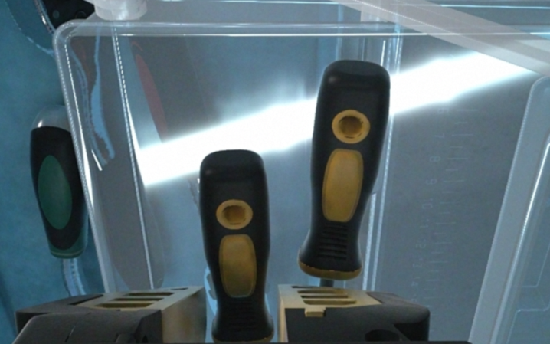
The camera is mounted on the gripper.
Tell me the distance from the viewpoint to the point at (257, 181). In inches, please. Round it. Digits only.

6

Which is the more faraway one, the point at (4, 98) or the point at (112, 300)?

point at (4, 98)

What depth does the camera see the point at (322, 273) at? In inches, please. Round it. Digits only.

7

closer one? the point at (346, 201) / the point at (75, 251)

point at (346, 201)

